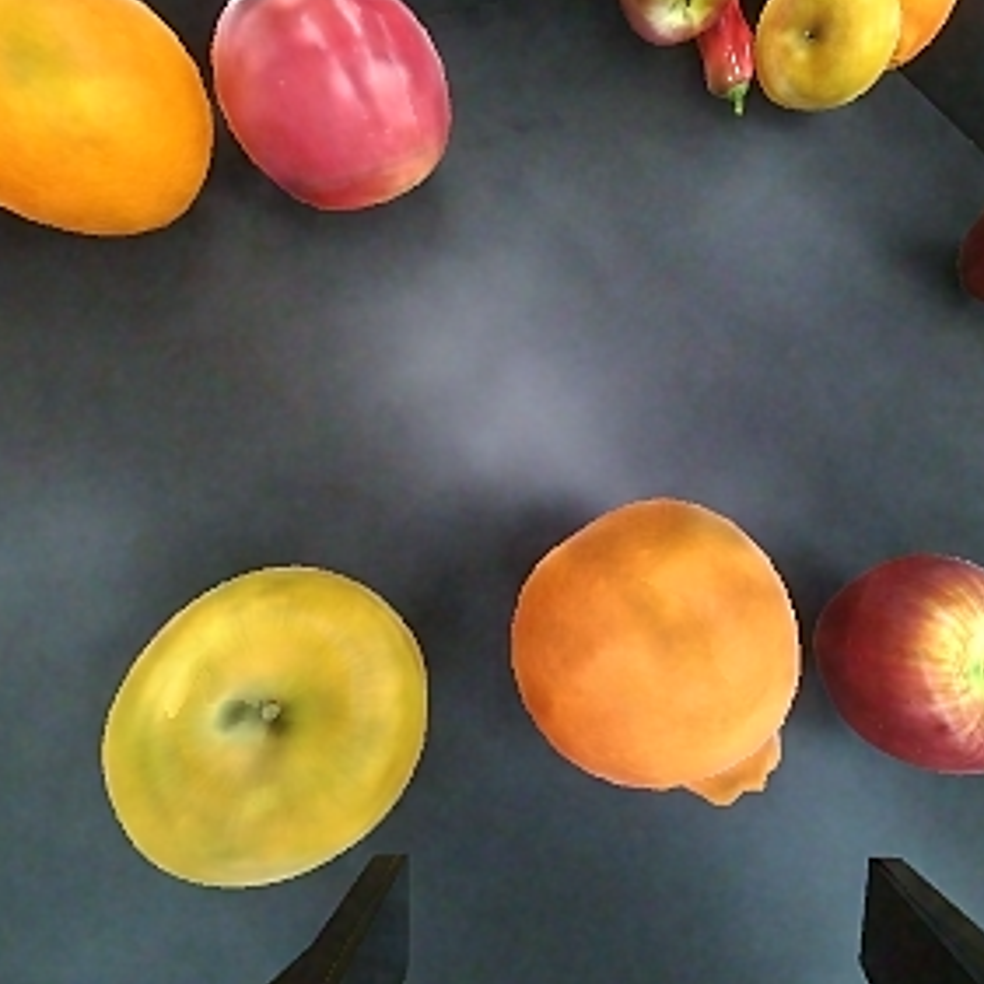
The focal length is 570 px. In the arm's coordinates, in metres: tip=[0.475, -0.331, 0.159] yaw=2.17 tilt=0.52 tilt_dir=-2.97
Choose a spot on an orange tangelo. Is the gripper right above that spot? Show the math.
Orange tangelo: at (646, 614)
Going straight down, the gripper lands at: (528, 776)
Offset right in the picture: about 0.019 m
Offset up in the picture: about 0.054 m
Picture right, in the arm's axes = (cos(yaw), sin(yaw)) = (cos(2.17), sin(2.17)) = (-0.564, 0.826)
Picture up, in the arm's axes = (-sin(yaw), cos(yaw)) = (-0.826, -0.564)
Move = offset right * picture right + offset up * picture up = 0.019 * (-0.564, 0.826) + 0.054 * (-0.826, -0.564) = (-0.055, -0.015) m
Target = tip + move = (0.475, -0.331) + (-0.055, -0.015) = (0.420, -0.346) m
Distance to move = sqrt((-0.055)^2 + (-0.015)^2) = 0.057 m
Lined up (within 0.02 m)? 0.057 >= 0.02, so no
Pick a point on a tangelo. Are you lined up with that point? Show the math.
Tangelo: at (131, 155)
Going straight down, the gripper lands at: (528, 776)
Offset right in the picture: about -0.165 m
Offset up in the picture: about 0.217 m
Picture right, in the arm's axes = (cos(yaw), sin(yaw)) = (cos(2.17), sin(2.17)) = (-0.564, 0.826)
Picture up, in the arm's axes = (-sin(yaw), cos(yaw)) = (-0.826, -0.564)
Move = offset right * picture right + offset up * picture up = -0.165 * (-0.564, 0.826) + 0.217 * (-0.826, -0.564) = (-0.086, -0.259) m
Target = tip + move = (0.475, -0.331) + (-0.086, -0.259) = (0.389, -0.590) m
Distance to move = sqrt((-0.086)^2 + (-0.259)^2) = 0.273 m
Lined up (within 0.02 m)? 0.273 >= 0.02, so no
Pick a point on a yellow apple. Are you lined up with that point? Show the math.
Yellow apple: at (246, 733)
Going straight down, the gripper lands at: (528, 776)
Offset right in the picture: about -0.086 m
Offset up in the picture: about 0.025 m
Picture right, in the arm's axes = (cos(yaw), sin(yaw)) = (cos(2.17), sin(2.17)) = (-0.564, 0.826)
Picture up, in the arm's axes = (-sin(yaw), cos(yaw)) = (-0.826, -0.564)
Move = offset right * picture right + offset up * picture up = -0.086 * (-0.564, 0.826) + 0.025 * (-0.826, -0.564) = (0.028, -0.085) m
Target = tip + move = (0.475, -0.331) + (0.028, -0.085) = (0.503, -0.416) m
Distance to move = sqrt(0.028^2 + (-0.085)^2) = 0.089 m
Lined up (within 0.02 m)? 0.089 >= 0.02, so no
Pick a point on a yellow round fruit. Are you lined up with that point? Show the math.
Yellow round fruit: at (828, 5)
Going straight down, the gripper lands at: (528, 776)
Offset right in the picture: about 0.158 m
Offset up in the picture: about 0.405 m
Picture right, in the arm's axes = (cos(yaw), sin(yaw)) = (cos(2.17), sin(2.17)) = (-0.564, 0.826)
Picture up, in the arm's axes = (-sin(yaw), cos(yaw)) = (-0.826, -0.564)
Move = offset right * picture right + offset up * picture up = 0.158 * (-0.564, 0.826) + 0.405 * (-0.826, -0.564) = (-0.424, -0.098) m
Target = tip + move = (0.475, -0.331) + (-0.424, -0.098) = (0.051, -0.429) m
Distance to move = sqrt((-0.424)^2 + (-0.098)^2) = 0.435 m
Lined up (within 0.02 m)? 0.435 >= 0.02, so no
